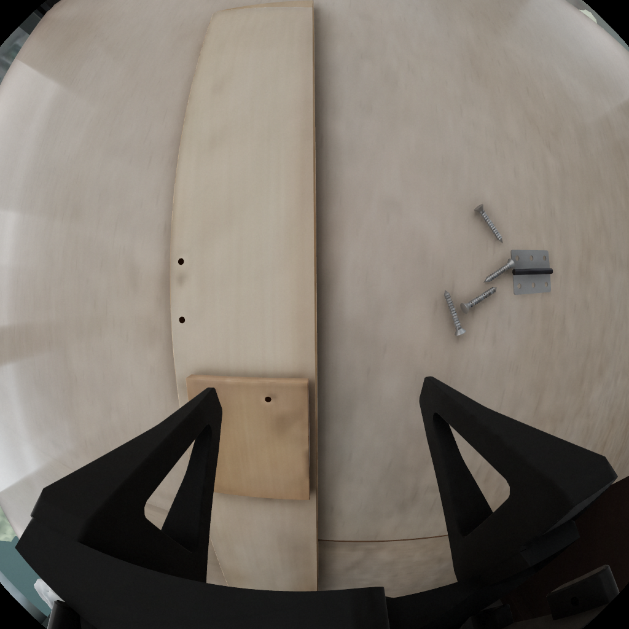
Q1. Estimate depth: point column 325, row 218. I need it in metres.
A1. 0.156 metres

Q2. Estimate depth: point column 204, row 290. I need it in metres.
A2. 0.147 metres

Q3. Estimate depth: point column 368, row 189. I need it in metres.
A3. 0.154 metres

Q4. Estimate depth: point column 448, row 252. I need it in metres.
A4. 0.156 metres

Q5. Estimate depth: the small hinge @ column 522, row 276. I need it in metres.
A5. 0.154 metres

